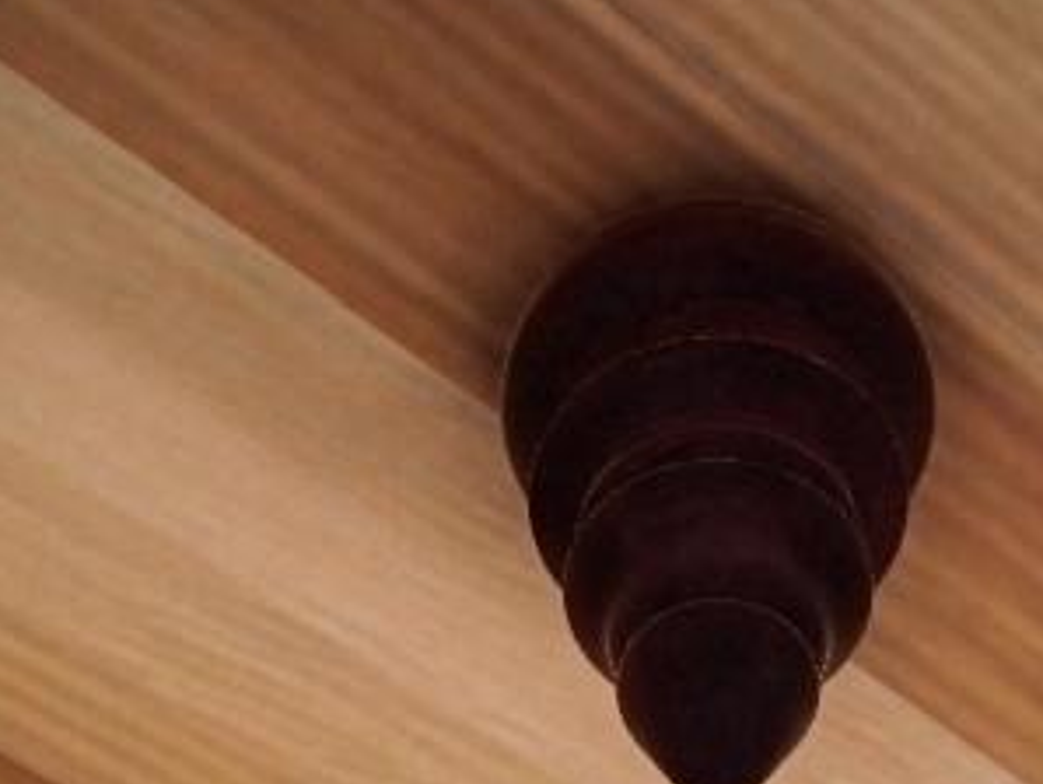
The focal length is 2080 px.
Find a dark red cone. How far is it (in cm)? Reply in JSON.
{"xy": [687, 575], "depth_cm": 13.4}
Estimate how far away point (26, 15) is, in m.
0.15
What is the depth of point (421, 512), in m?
0.18
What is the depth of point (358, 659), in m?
0.19
